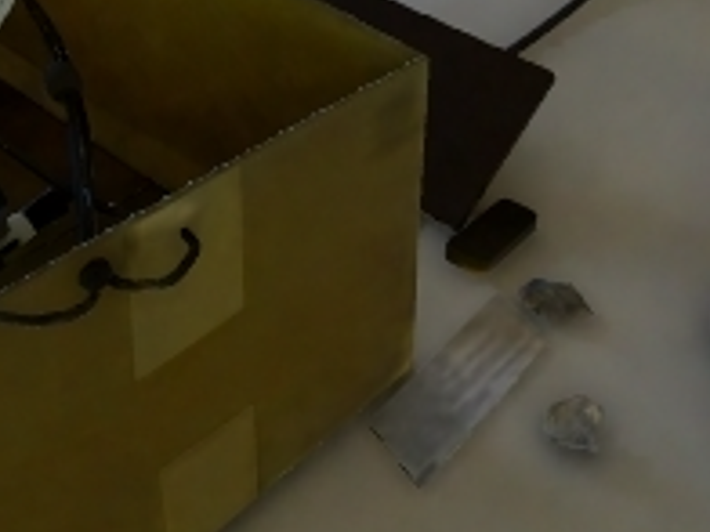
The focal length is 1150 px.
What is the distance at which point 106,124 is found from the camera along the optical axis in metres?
0.812

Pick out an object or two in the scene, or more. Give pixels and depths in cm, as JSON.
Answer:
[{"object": "small black block", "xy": [487, 244], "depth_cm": 87.9}]

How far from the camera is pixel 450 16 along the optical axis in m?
1.159

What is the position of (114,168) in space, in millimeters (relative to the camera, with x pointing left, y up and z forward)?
(192, 81, 944)

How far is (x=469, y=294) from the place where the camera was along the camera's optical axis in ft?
2.825

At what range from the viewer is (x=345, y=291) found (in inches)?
26.55

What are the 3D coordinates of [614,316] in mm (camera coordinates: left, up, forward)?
(-195, -37, 847)

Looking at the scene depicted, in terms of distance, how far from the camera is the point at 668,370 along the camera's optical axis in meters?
0.808

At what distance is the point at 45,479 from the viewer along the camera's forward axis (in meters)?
0.554

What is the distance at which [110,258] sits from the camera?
1.671 ft

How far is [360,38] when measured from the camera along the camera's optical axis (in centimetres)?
63.5
